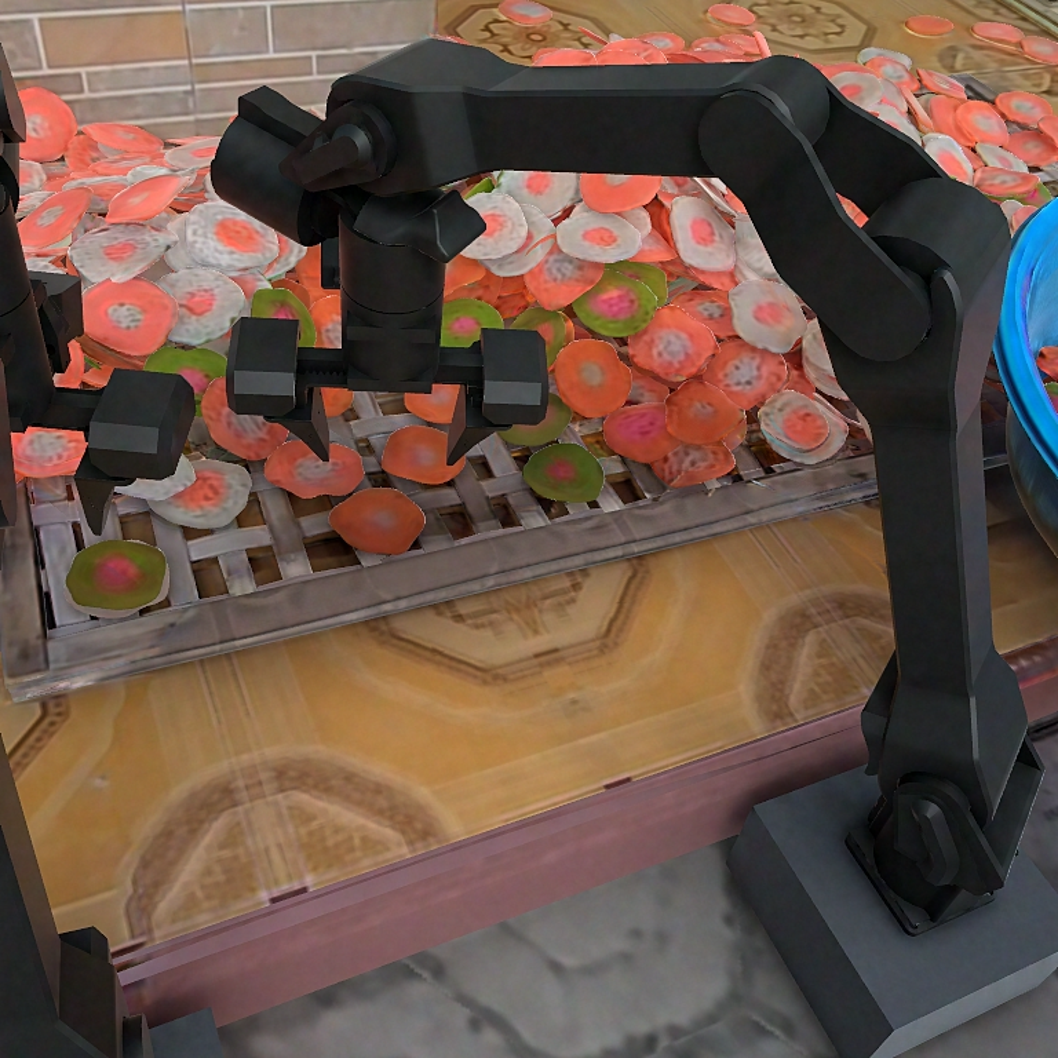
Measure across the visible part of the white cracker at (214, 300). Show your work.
True size ≈ 4.8 cm
Endpoints: (177, 309), (243, 294)
Size in pixels = √((243 − 177)² + (309 − 294)²) = 68 px
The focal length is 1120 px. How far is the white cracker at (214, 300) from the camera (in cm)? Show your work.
Distance from the camera = focal length × true size / size in pixels = 1120 × 4.8 / 68 = 79.1 cm
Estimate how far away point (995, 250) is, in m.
0.436
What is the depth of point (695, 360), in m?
0.878
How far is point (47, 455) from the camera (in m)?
0.751
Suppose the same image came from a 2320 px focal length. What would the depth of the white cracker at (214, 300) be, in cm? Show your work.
Distance from the camera = focal length × true size / size in pixels = 2320 × 4.8 / 68 = 163.8 cm
